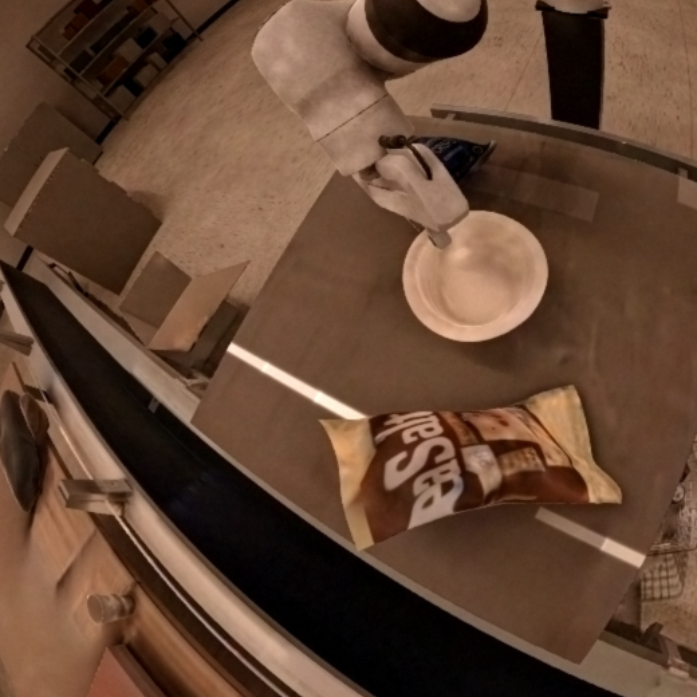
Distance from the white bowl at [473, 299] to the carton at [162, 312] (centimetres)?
194.6
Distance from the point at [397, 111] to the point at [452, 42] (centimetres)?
9.6
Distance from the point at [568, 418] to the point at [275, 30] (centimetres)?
45.7
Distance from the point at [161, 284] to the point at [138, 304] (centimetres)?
15.9
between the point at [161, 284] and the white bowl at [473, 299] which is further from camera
point at [161, 284]
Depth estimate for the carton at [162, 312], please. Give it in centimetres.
198.9
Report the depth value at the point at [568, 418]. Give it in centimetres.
35.5
